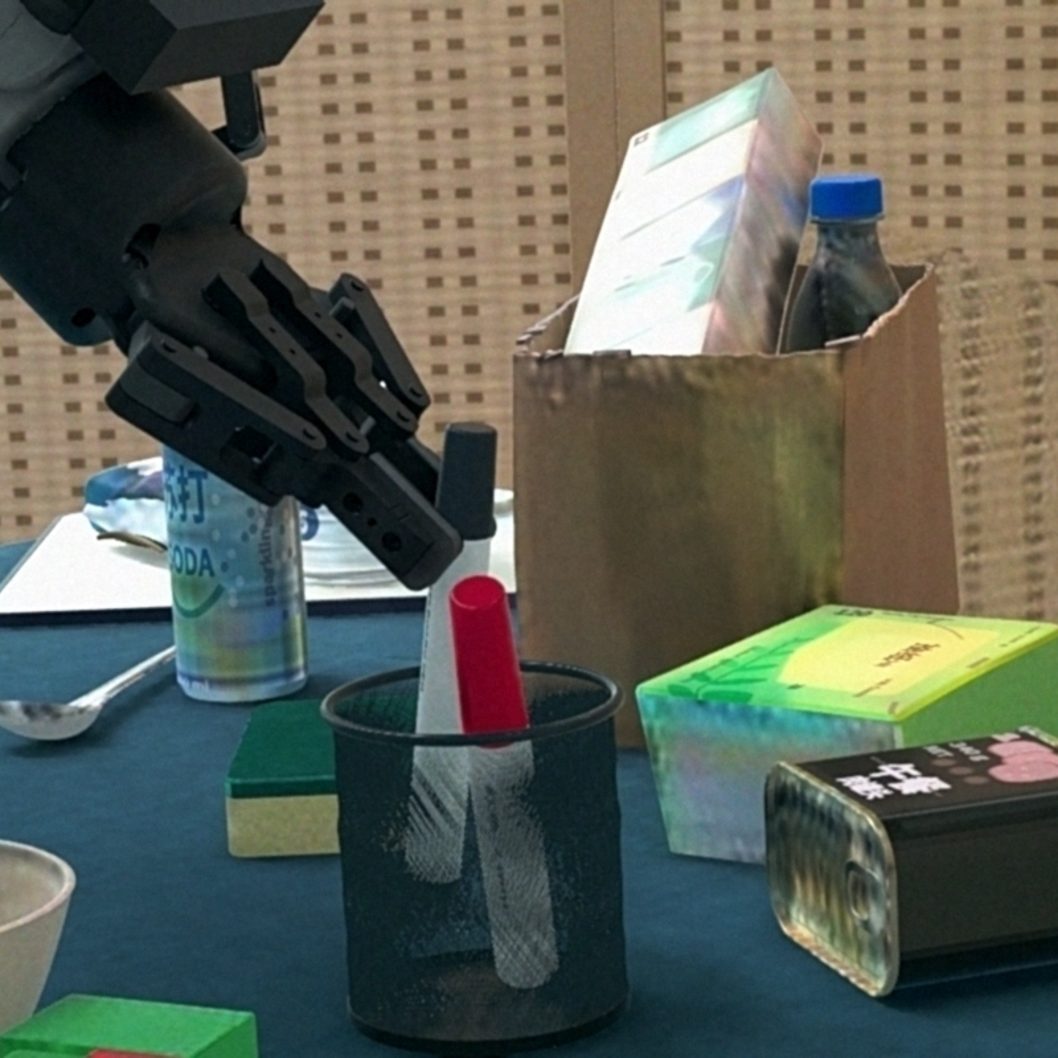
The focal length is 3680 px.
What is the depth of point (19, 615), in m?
1.634
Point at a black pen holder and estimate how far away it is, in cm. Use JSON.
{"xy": [439, 1008], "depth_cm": 106.1}
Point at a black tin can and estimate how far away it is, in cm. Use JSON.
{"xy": [985, 843], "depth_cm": 108.2}
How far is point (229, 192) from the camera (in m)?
1.088
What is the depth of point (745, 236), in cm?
143.9
